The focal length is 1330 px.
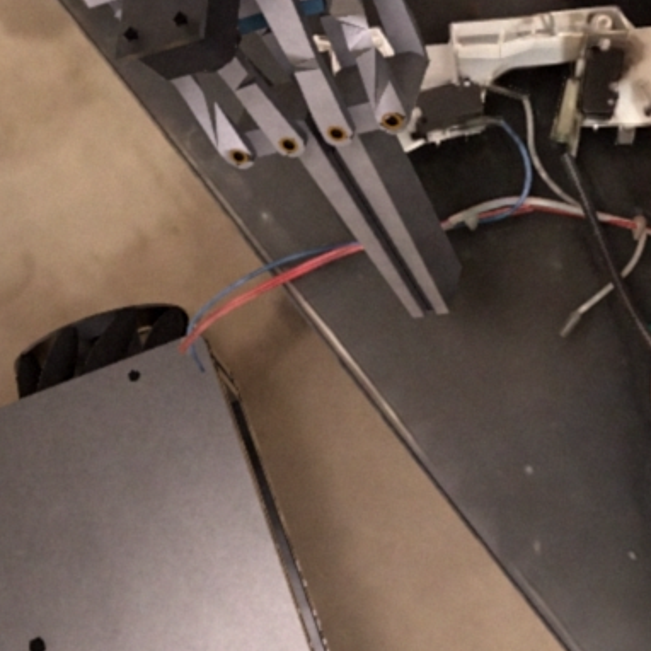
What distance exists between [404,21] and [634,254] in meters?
0.18

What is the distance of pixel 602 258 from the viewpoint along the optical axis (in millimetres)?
515

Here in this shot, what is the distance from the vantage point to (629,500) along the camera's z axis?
513 mm

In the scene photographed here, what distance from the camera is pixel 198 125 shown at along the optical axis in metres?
0.57

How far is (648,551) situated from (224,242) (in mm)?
928

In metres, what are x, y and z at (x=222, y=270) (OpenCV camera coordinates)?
(-0.108, -0.058, 1.384)

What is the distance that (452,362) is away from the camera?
53.2 centimetres

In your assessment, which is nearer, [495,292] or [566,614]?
[566,614]

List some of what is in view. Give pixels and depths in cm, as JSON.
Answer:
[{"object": "door switch assembly", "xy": [450, 92], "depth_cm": 53.2}]

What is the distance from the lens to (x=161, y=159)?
142.2 cm

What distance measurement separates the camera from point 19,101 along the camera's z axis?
145.5 centimetres

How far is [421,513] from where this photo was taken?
4.279ft

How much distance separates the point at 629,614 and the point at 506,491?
0.06 m

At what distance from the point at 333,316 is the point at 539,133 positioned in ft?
0.38

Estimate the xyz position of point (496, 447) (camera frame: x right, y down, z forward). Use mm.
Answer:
(66, 47, 522)

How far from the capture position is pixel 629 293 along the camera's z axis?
1.669ft
